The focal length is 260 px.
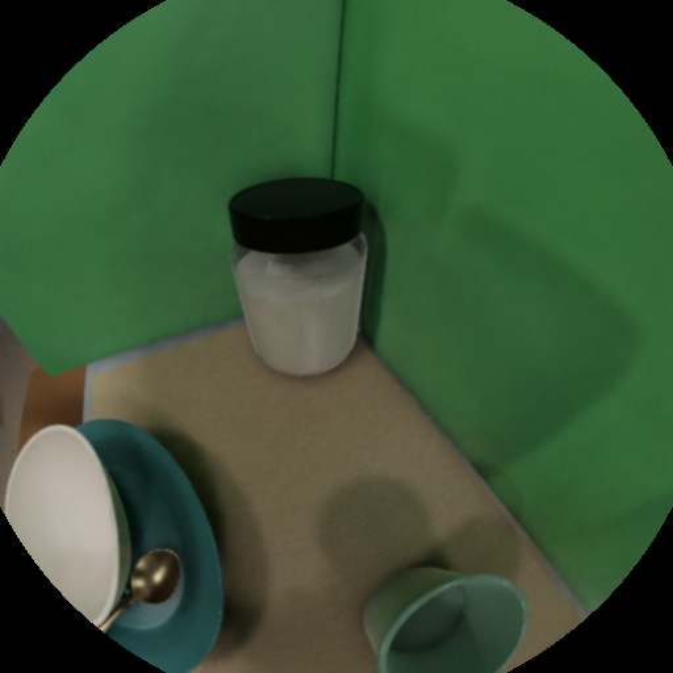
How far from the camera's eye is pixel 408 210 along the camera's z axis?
0.553ft

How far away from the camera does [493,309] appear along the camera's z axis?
0.14 meters

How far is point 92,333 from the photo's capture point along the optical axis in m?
0.23

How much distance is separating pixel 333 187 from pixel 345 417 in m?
0.20

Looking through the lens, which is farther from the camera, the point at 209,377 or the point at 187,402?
the point at 209,377

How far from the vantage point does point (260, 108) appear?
0.511ft

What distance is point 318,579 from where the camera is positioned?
13.4cm

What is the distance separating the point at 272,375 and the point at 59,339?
12.09 inches

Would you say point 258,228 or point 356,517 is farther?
point 356,517

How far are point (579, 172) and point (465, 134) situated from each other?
0.07m

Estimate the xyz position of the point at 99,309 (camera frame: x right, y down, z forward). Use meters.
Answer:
(-0.278, -0.032, 0.214)

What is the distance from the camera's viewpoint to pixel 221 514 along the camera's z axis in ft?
0.53

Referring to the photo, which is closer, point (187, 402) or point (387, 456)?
point (387, 456)

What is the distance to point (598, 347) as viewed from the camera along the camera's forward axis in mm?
81

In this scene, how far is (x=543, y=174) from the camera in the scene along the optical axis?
0.255 ft

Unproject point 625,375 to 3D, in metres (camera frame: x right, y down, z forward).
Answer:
(0.141, 0.019, 0.069)

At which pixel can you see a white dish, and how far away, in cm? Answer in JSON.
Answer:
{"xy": [63, 443], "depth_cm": 12.1}

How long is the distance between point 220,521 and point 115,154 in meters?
0.32
